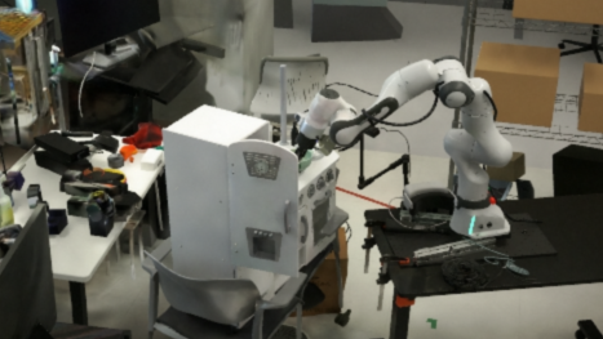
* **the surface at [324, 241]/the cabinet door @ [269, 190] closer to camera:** the cabinet door @ [269, 190]
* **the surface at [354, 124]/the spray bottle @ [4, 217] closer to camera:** the surface at [354, 124]
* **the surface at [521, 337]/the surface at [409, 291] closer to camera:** the surface at [409, 291]
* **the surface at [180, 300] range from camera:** 12.0 ft
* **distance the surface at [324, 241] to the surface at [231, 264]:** 2.3 ft
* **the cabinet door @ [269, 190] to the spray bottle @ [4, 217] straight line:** 4.2 ft
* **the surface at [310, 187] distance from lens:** 12.9 ft
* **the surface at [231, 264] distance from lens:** 11.7 ft
